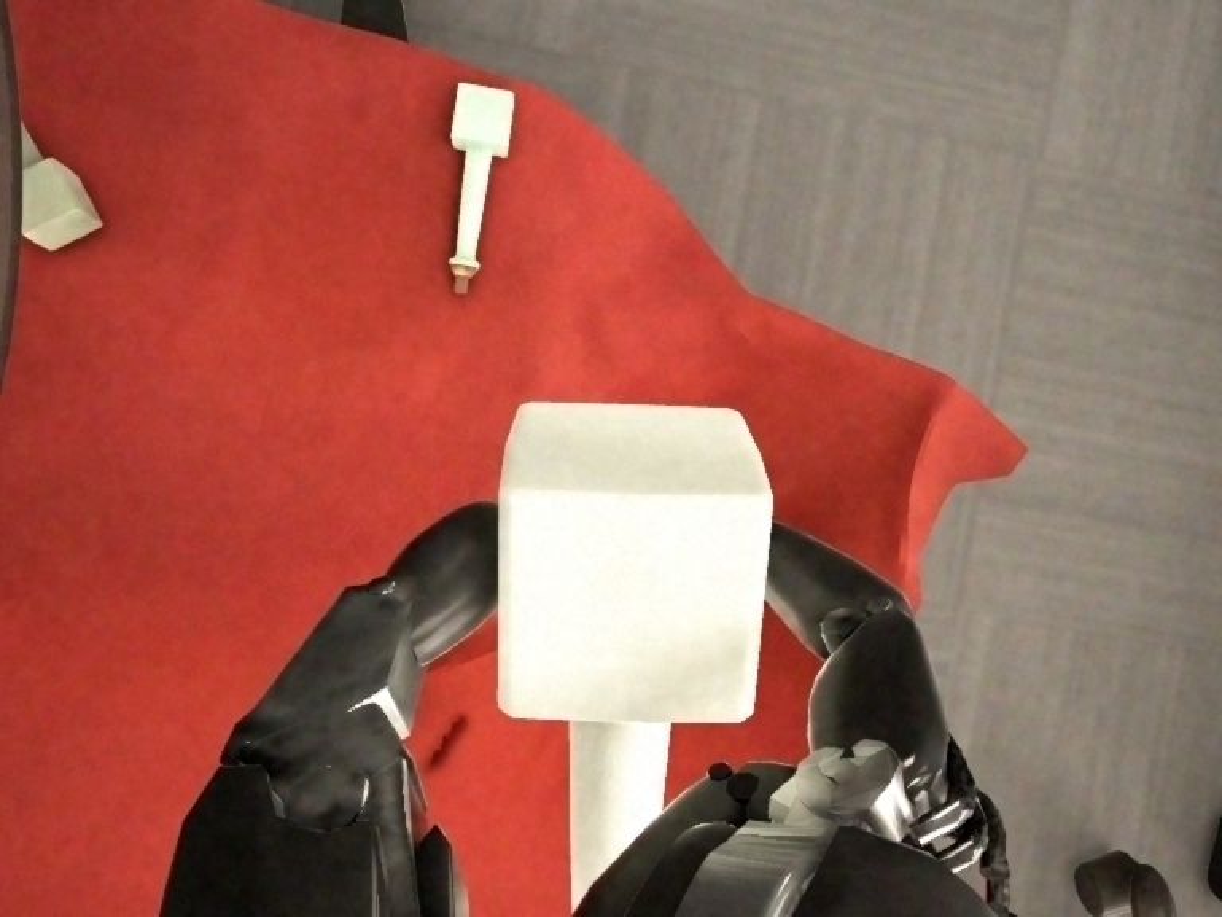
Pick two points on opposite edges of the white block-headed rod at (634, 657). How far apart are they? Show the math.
Actual span ≈ 4.1 cm
Endpoints: (498, 657), (758, 657)
Span in the image = 758 − 498 = 260 px
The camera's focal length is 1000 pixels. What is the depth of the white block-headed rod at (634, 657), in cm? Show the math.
Depth = focal length × actual span ÷ span in the image = 1000 × 4.1 ÷ 260 = 15.8 cm
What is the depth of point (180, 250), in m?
0.741
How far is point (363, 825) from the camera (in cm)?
13.1
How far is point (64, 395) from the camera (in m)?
0.726
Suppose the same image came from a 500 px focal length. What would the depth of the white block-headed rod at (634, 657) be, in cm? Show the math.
Depth = focal length × actual span ÷ span in the image = 500 × 4.1 ÷ 260 = 7.9 cm
